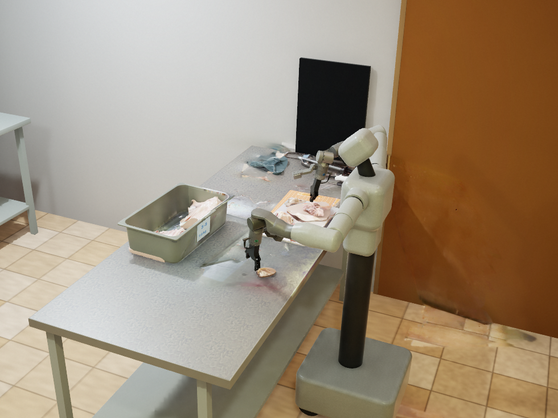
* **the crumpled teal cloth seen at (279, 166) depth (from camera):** 4.04 meters
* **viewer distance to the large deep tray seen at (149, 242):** 2.99 meters
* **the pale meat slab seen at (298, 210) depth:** 3.45 meters
